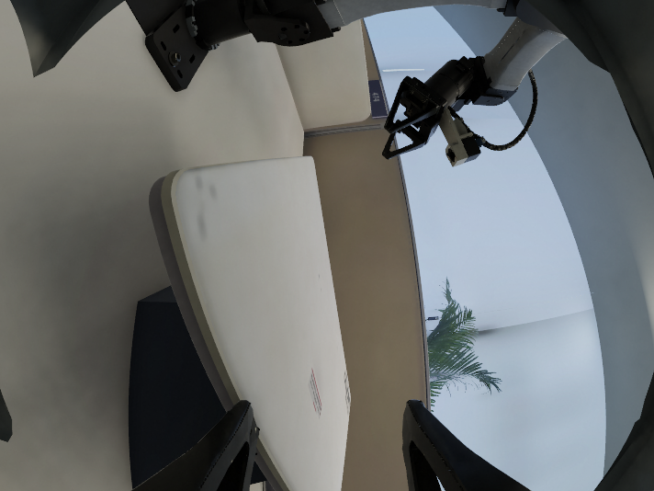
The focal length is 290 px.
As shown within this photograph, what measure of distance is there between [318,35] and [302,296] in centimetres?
27.2

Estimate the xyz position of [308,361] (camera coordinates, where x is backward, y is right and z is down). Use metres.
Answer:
(-0.184, -0.013, 0.078)

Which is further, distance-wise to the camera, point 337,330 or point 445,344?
point 445,344

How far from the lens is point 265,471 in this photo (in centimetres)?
11.2

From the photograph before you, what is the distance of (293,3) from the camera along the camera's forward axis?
8.36 inches

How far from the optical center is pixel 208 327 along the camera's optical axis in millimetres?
82

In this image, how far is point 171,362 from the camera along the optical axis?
158 mm

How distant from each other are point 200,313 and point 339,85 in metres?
0.755

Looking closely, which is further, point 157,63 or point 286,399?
point 157,63

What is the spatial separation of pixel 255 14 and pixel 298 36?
0.052 meters

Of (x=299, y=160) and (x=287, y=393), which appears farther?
(x=299, y=160)

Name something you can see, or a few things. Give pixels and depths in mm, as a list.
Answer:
- closed silver laptop (264, 279): 130 mm
- palm (448, 328): 1733 mm

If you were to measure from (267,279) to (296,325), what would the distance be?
48 mm

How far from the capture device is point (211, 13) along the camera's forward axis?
21.2cm

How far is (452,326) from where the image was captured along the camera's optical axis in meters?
1.720

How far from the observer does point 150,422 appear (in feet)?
0.467

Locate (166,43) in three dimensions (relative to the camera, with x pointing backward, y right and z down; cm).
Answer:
(-19.1, -14.6, -18.3)

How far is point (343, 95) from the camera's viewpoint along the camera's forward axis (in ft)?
2.357
